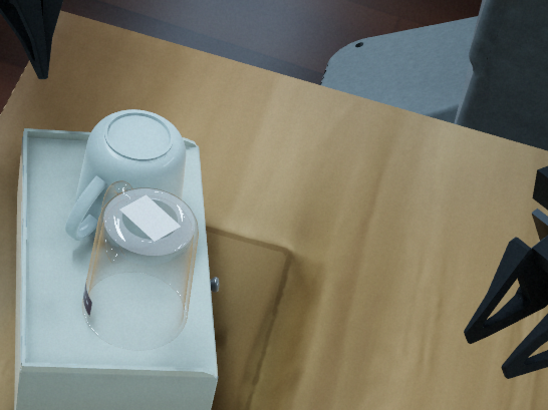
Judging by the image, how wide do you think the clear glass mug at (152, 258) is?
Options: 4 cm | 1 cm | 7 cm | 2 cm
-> 7 cm
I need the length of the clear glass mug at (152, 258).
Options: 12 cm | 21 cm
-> 12 cm
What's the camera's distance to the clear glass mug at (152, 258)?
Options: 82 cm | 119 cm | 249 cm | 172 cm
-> 119 cm
